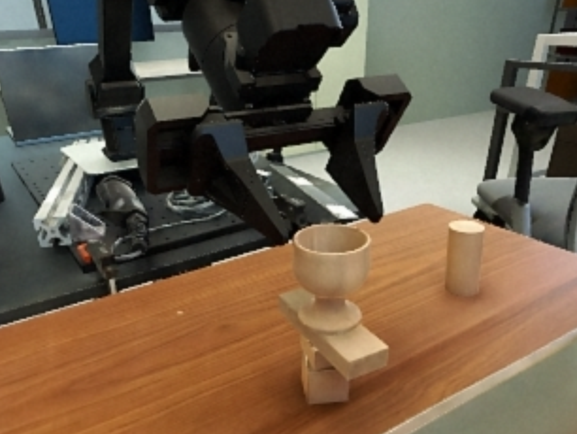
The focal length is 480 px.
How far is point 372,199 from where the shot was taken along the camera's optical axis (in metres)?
0.31

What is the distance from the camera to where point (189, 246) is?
2.131 ft

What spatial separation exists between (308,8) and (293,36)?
0.02 m

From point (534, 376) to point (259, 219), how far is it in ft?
0.63

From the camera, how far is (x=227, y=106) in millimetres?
338

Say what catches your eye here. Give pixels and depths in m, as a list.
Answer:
- wooden cup [346,261]: 0.275 m
- wooden cylinder [466,255]: 0.445 m
- wooden rectangular block [346,348]: 0.283 m

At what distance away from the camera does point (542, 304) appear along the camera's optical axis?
439 mm

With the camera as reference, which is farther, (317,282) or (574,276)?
(574,276)

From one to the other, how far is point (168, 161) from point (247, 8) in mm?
102

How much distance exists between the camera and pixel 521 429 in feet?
0.50

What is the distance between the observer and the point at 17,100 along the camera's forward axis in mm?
1167

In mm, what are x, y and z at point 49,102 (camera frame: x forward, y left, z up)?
(1208, 579, 265)

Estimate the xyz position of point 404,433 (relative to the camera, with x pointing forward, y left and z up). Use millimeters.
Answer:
(95, -24, -45)

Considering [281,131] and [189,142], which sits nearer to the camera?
[189,142]

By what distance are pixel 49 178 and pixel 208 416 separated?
753mm

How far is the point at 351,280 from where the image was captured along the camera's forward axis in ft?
0.92

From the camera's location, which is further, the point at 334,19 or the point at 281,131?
the point at 281,131

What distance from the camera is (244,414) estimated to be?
31.1 cm
